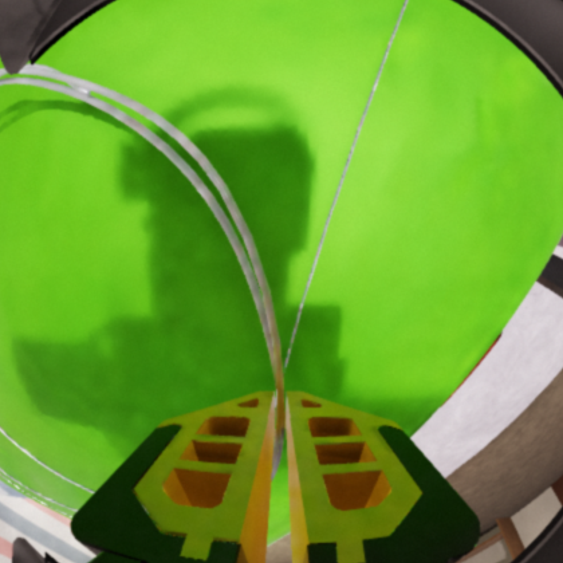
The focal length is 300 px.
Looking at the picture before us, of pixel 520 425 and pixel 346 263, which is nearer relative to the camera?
pixel 346 263

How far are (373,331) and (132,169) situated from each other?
12.0 cm

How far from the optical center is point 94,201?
0.102 meters

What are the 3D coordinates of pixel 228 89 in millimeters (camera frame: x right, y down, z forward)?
(-18, -68, 91)

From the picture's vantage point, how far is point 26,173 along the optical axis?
0.093 meters

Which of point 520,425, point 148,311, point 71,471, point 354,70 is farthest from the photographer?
point 520,425

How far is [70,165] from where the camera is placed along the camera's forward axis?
3.74 inches

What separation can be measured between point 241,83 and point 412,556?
0.127m

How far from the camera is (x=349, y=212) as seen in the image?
4.29 inches

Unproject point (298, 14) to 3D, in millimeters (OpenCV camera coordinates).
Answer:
(6, -98, 80)

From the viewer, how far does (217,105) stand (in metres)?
0.093

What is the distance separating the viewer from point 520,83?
8.6 centimetres

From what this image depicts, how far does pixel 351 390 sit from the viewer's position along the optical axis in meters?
0.141

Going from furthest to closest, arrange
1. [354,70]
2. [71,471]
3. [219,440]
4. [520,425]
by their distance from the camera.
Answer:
[520,425] → [71,471] → [354,70] → [219,440]

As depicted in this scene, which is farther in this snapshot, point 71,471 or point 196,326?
point 71,471

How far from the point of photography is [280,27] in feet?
0.269

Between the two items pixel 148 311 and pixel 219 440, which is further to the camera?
pixel 148 311

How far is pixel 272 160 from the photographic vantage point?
0.101m

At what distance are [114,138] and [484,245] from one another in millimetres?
159

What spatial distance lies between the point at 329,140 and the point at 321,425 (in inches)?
3.60

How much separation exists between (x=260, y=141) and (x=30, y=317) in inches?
5.50

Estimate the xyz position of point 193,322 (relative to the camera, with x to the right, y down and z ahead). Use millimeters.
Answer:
(-37, 17, 123)

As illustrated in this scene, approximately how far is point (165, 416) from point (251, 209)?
11.7cm
